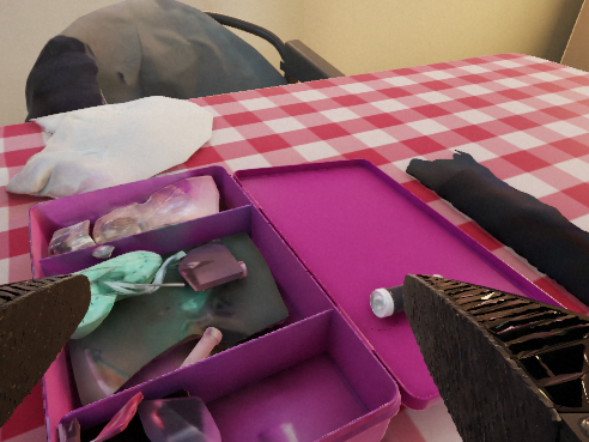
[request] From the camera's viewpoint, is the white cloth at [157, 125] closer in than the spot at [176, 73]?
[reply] Yes
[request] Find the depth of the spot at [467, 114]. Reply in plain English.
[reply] The z-distance from the camera to the spot at [467, 114] is 0.671 m.
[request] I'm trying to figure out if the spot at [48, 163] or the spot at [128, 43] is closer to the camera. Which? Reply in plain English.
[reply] For the spot at [48, 163] versus the spot at [128, 43], closer to the camera is the spot at [48, 163].
